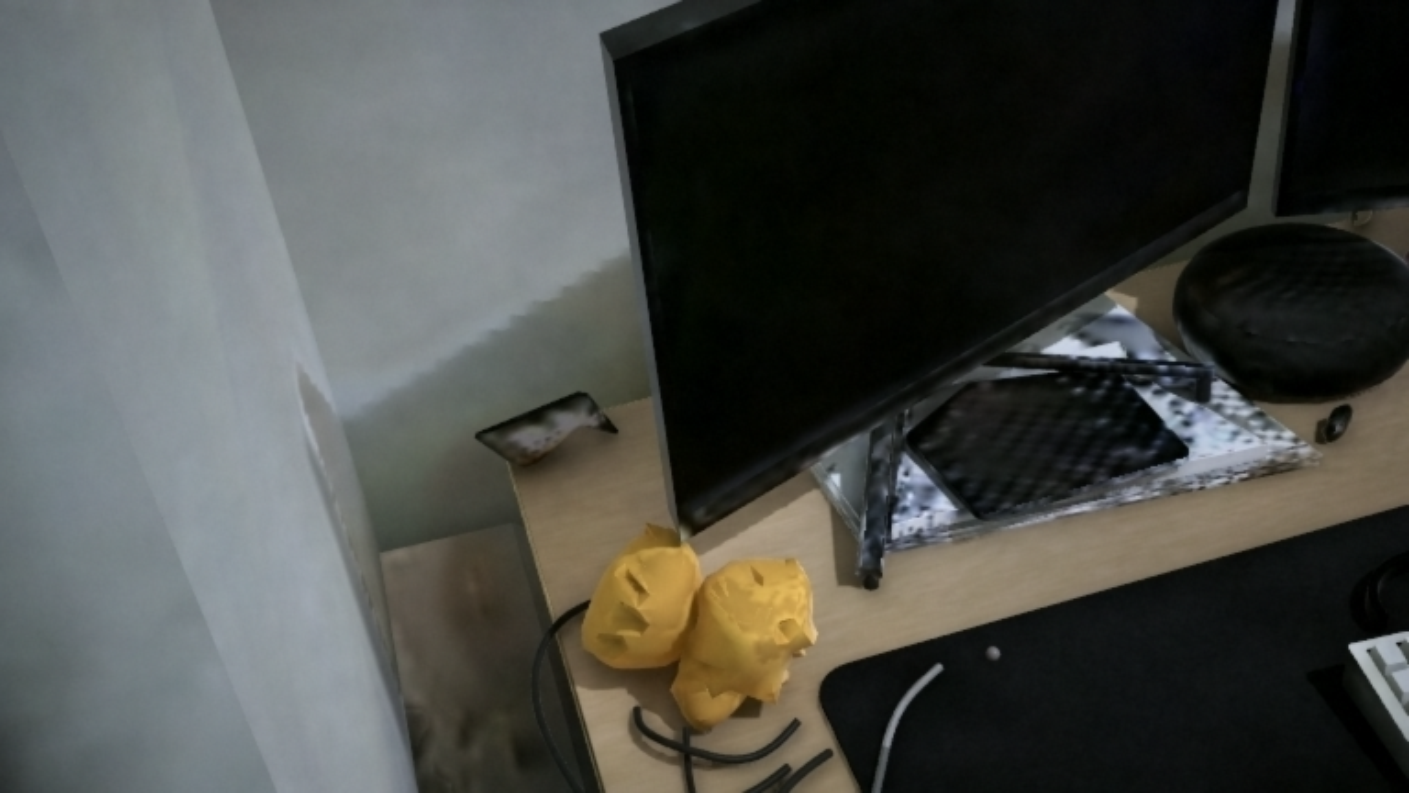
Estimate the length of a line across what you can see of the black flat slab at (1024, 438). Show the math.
True span ~ 16.8 cm
Edge pixels: (928, 466), (1148, 403)
Apparent span = sqrt((1148 - 928)**2 + (466 - 403)**2) = 229 px
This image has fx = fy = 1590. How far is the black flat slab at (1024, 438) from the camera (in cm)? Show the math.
Depth = focal length * true span / apparent span = 1590 * 16.8 / 229 = 116.6 cm
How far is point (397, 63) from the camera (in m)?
1.161
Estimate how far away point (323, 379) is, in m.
1.252
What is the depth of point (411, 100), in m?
1.180
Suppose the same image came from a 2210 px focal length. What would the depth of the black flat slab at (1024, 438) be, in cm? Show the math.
Depth = focal length * true span / apparent span = 2210 * 16.8 / 229 = 162.1 cm
